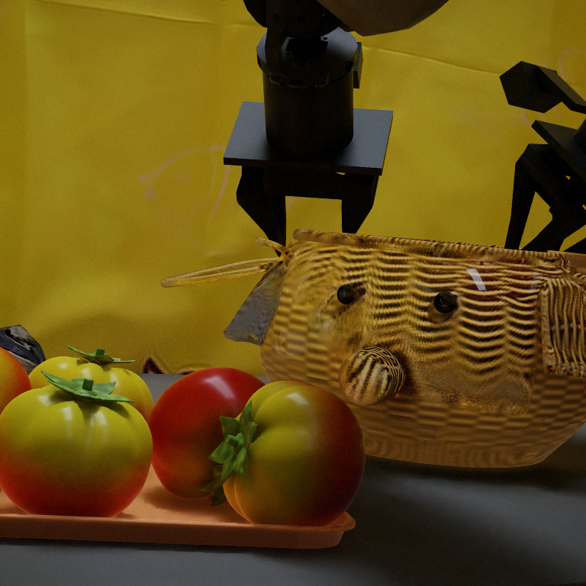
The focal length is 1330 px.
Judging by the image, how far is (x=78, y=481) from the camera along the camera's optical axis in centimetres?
57.6

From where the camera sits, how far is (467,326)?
0.793m

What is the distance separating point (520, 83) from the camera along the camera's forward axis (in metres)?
0.964

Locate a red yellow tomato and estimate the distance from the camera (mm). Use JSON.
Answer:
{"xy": [274, 439], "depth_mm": 594}

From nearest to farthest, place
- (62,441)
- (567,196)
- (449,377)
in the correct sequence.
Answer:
(62,441) < (449,377) < (567,196)

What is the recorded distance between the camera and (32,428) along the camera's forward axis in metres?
0.581

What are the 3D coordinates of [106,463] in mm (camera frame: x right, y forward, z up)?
(-81, 580, -74)

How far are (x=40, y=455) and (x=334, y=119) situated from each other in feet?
1.116

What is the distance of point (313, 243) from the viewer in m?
0.857

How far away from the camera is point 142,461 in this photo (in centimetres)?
60.0

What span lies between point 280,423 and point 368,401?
0.190 m

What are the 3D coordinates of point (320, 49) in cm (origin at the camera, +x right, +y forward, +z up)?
(1.7, 83.1, 15.3)

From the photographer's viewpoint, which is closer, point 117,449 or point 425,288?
point 117,449

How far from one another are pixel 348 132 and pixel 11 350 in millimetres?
282

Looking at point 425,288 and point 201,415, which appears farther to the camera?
point 425,288

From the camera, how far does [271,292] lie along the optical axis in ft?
2.840

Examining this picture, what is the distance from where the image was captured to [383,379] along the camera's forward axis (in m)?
0.776

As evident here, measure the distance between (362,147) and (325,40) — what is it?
73mm
